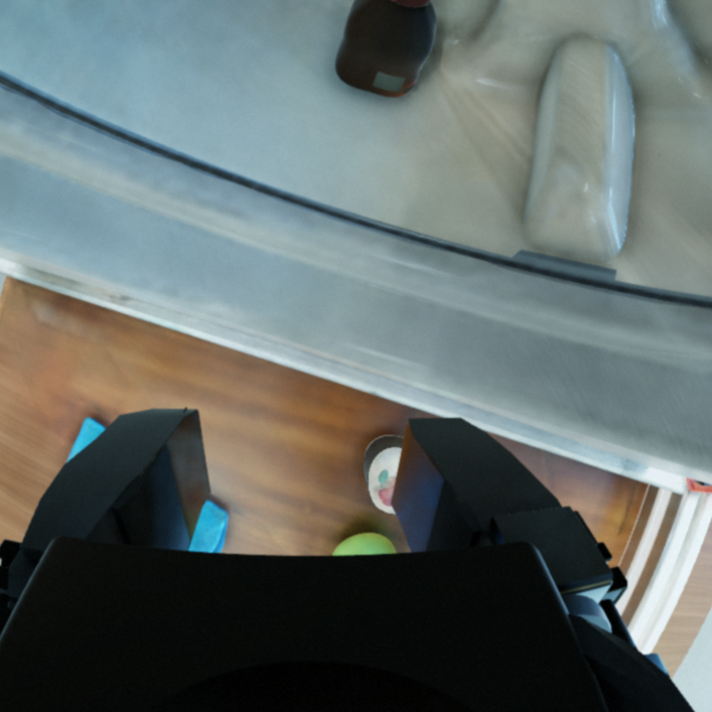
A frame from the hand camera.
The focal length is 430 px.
Query: Give the straight-line distance between the spot at pixel (394, 170) and the tool tip. (Unit: cm) Just the number.
Result: 9.1
Query: The spot at pixel (570, 348) is how far from the camera, in cm? Just the number.
Result: 11.4
Query: In camera terms, does the TCP go up or down to point at the spot at pixel (570, 348)?
Result: up
Query: Which way is the spot at pixel (570, 348) from the fingertips, left or right, and how far, in cm?
Result: 8.2 to the right
